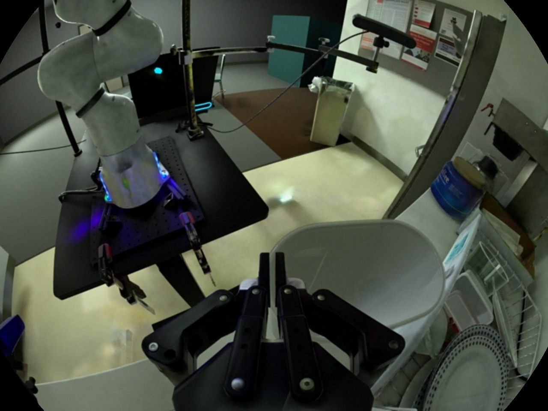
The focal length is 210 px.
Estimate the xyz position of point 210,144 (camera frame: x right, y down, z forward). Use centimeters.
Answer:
(-21.9, -20.9, 69.0)

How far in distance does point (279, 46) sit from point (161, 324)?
1380 millimetres

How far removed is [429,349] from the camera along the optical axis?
0.775 feet

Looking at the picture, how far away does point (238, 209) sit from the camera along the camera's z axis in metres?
0.50

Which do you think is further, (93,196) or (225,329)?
(93,196)

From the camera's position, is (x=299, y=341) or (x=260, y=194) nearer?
(x=299, y=341)

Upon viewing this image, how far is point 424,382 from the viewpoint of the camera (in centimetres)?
19.5

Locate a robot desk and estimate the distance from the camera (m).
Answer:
[120, 244], 0.387 m

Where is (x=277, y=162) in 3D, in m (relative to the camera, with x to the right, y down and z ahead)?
(0.031, -0.421, 2.050)

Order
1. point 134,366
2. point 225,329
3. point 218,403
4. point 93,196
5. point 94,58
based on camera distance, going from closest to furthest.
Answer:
point 218,403, point 225,329, point 94,58, point 134,366, point 93,196

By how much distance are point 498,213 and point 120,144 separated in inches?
44.20

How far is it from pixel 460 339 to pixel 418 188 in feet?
3.71

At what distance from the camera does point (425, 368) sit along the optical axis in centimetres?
24.2

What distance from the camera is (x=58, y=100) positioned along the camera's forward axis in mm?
201

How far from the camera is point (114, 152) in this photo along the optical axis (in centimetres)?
32.5

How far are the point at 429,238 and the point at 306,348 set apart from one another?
0.58 meters

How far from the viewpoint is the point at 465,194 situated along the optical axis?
0.47 m

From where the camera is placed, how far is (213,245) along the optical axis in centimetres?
136.0
